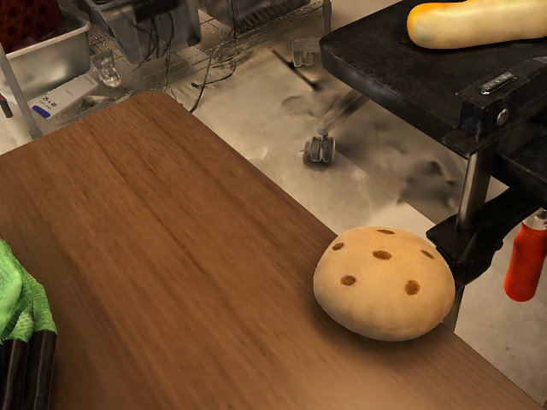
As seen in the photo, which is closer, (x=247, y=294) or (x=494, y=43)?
(x=247, y=294)

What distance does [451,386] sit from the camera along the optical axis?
0.727 ft

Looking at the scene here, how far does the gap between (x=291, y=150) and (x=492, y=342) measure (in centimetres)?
66.3

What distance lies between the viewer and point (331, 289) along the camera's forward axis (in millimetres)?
230

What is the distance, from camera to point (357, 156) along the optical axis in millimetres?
1429

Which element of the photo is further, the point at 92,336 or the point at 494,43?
the point at 494,43

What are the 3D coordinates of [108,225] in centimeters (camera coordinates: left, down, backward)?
(8.4, 1.0, -30.2)

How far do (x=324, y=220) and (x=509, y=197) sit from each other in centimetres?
92.9

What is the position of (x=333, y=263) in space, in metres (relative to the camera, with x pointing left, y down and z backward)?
(-0.024, 0.023, -0.236)

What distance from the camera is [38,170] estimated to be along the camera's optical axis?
340 millimetres

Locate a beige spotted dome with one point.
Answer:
(403, 278)

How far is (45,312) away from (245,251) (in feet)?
0.30

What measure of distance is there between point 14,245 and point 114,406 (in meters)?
0.11

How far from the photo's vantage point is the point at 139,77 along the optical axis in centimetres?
178.9

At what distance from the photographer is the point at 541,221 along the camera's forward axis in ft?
1.25

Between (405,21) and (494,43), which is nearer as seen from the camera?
(494,43)

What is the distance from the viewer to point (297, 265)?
0.27 metres

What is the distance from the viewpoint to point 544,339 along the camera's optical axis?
1.03 m
